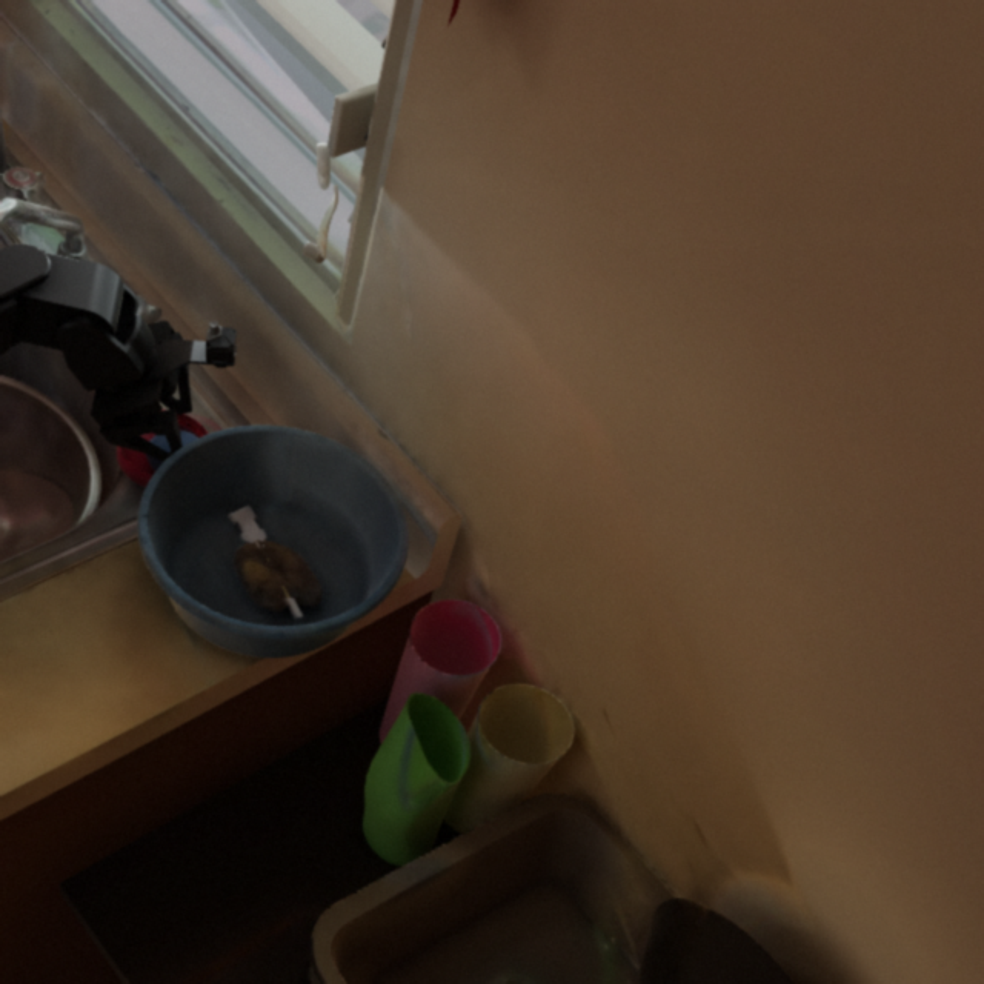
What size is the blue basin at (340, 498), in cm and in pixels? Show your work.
True size ≈ 22.6 cm
Edge pixels: (206, 435), (342, 634)
Apparent size = √((342 - 206)² + (634 - 435)²) = 241 px
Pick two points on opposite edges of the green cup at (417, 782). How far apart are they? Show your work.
True size ≈ 7.8 cm
Edge pixels: (372, 762), (451, 797)
Apparent size = √((451 - 372)² + (797 - 762)²) = 86 px
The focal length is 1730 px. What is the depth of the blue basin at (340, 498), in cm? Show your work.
Depth = focal length × true size / apparent size = 1730 × 22.6 / 241 = 162.2 cm
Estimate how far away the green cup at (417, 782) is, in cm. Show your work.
Depth = focal length × true size / apparent size = 1730 × 7.8 / 86 = 156.9 cm
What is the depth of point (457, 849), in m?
1.547
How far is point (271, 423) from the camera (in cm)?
171.3
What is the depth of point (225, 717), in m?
1.578
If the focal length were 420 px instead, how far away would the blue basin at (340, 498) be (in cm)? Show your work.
Depth = focal length × true size / apparent size = 420 × 22.6 / 241 = 39.4 cm
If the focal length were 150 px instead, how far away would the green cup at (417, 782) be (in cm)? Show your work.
Depth = focal length × true size / apparent size = 150 × 7.8 / 86 = 13.6 cm
